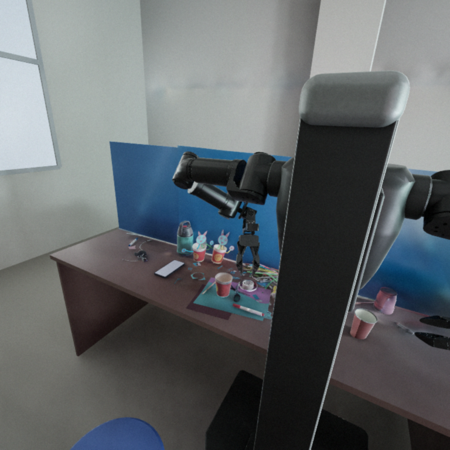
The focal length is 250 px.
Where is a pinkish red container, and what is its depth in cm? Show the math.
Location: (388, 299)
Edges: (381, 313), (389, 288)
Span in the image = √((389 - 381)² + (313 - 288)²) = 26 px
Physical span ≈ 10.8 cm
Distance = focal length × physical span / span in the image = 250 × 10.8 / 26 = 103.8 cm
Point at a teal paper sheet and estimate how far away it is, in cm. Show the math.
Location: (208, 305)
Edges: (196, 293), (268, 308)
Span in the image = √((268 - 196)² + (308 - 293)²) = 74 px
Physical span ≈ 31.2 cm
Distance = focal length × physical span / span in the image = 250 × 31.2 / 74 = 105.4 cm
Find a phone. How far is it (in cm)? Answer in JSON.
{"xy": [168, 269], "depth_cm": 126.8}
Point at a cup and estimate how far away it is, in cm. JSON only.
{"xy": [218, 251], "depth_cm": 132.1}
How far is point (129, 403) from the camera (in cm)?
137.8
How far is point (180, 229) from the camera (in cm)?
137.6
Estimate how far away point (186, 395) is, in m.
1.434
